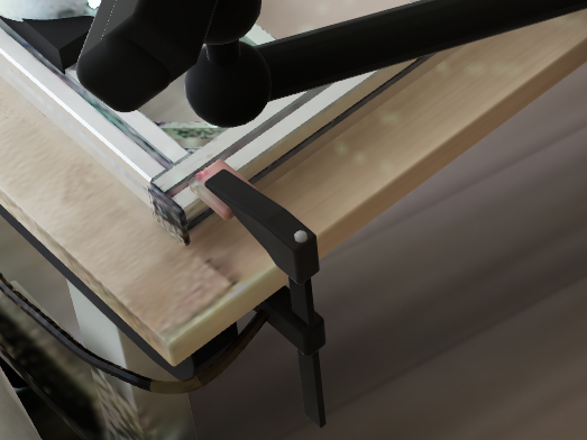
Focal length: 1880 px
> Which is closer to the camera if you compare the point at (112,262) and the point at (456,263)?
The point at (112,262)
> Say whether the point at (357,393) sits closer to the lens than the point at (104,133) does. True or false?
False
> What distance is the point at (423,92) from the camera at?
4.6 ft
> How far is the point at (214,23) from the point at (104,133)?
2.0 ft
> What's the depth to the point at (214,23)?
2.5 ft
